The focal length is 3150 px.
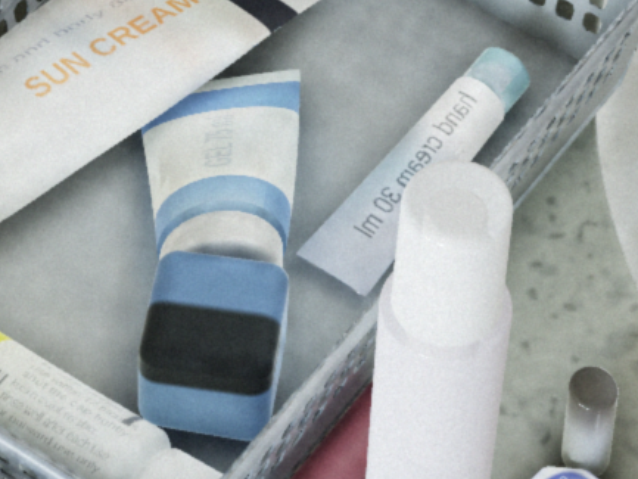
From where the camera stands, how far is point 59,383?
755 millimetres

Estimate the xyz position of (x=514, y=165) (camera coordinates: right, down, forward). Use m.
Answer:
(0.049, -0.019, 0.795)

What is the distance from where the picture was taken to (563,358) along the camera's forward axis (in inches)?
31.51

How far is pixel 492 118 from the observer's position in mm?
827

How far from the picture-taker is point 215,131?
2.666 feet

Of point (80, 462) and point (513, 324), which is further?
point (513, 324)

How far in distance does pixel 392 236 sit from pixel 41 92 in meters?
0.097

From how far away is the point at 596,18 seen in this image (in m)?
0.868

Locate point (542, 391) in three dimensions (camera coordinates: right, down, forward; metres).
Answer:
(0.056, 0.038, 0.794)

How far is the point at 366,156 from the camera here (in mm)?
833

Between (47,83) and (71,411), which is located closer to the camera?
(71,411)

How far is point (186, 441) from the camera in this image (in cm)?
77.9

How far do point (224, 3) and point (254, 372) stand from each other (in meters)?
0.133

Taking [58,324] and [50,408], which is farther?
[58,324]

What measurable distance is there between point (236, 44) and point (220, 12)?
0.038ft

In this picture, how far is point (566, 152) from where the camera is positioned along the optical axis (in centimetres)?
84.0

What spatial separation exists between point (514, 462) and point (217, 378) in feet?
0.264
